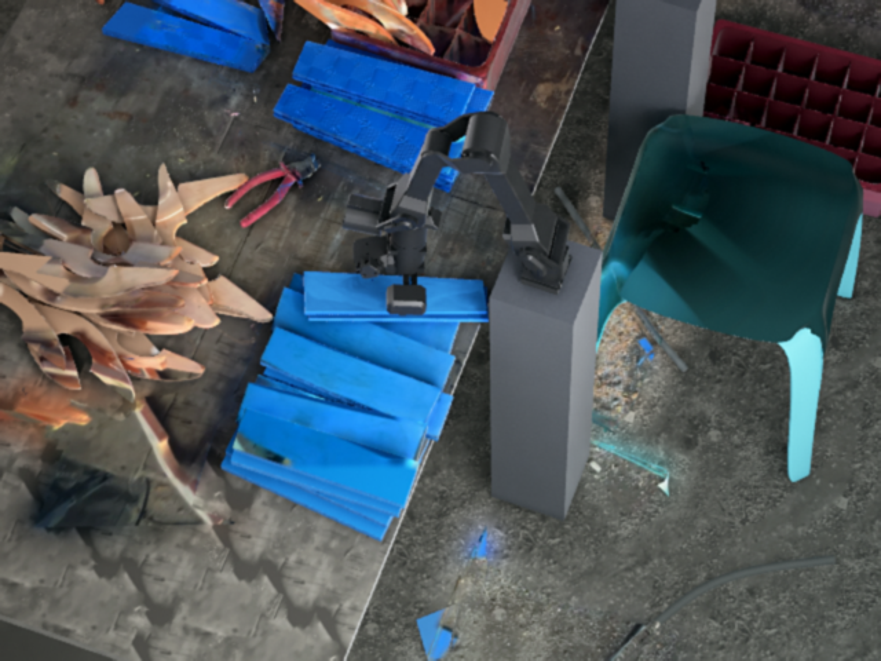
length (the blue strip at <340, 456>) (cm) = 29
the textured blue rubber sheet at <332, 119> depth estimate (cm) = 461
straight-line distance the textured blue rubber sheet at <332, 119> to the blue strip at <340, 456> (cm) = 59
